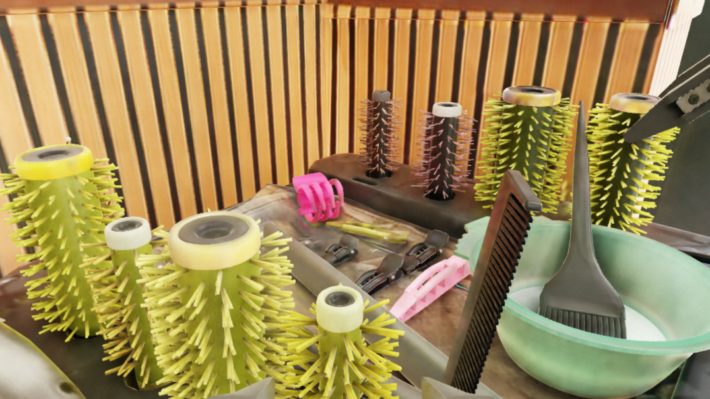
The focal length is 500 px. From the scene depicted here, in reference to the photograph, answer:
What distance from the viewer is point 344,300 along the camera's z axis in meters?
0.145

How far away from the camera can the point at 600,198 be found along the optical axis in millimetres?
364

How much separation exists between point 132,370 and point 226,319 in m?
0.122

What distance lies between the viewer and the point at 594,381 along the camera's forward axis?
24.4cm

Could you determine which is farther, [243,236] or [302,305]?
[302,305]

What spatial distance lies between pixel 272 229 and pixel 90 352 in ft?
0.520

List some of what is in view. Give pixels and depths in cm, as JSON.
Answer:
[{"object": "pink round brush", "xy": [379, 108], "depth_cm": 46.2}, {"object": "small green round brush", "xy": [345, 310], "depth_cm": 13.7}, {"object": "pink hair clip", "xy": [404, 308], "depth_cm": 30.9}, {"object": "yellow hair clip", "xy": [364, 231], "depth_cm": 42.4}, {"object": "standing comb", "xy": [491, 262], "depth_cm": 14.6}]

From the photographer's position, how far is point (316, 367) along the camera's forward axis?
0.140m

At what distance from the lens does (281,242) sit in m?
0.174

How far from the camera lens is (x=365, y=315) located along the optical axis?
0.287 m

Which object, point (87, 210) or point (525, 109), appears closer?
point (87, 210)

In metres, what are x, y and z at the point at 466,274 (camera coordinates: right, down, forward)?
(0.081, 0.055, 0.365)

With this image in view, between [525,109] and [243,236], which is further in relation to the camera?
[525,109]

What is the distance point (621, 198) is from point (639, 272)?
68mm

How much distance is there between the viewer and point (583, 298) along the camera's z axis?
0.293 metres

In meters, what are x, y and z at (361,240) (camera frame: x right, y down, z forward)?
(0.006, 0.035, 0.423)

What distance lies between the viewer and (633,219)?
1.176 feet

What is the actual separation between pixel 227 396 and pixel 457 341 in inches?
3.13
